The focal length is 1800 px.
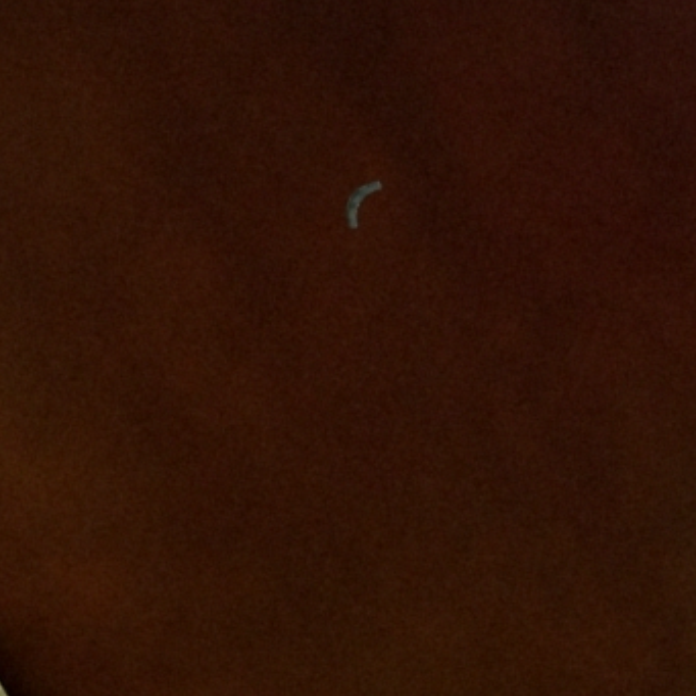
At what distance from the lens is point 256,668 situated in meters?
0.278

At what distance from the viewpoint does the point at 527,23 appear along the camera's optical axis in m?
0.242

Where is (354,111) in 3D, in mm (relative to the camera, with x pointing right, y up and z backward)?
(1, 32, -242)

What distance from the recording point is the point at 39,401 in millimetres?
252

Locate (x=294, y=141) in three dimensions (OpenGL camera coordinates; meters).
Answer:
(-0.007, 0.028, -0.243)

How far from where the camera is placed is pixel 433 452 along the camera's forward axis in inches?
10.52

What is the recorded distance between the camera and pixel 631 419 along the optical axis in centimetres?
27.1

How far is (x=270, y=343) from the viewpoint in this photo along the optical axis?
255 millimetres

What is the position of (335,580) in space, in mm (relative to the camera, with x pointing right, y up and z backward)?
(-2, -35, -273)

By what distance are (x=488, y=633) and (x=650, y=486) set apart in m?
0.034

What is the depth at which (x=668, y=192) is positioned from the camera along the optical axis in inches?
10.10

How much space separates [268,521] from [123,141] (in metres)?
0.063

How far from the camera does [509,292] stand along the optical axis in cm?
25.8

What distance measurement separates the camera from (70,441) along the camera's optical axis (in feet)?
0.837

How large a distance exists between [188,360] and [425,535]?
47mm
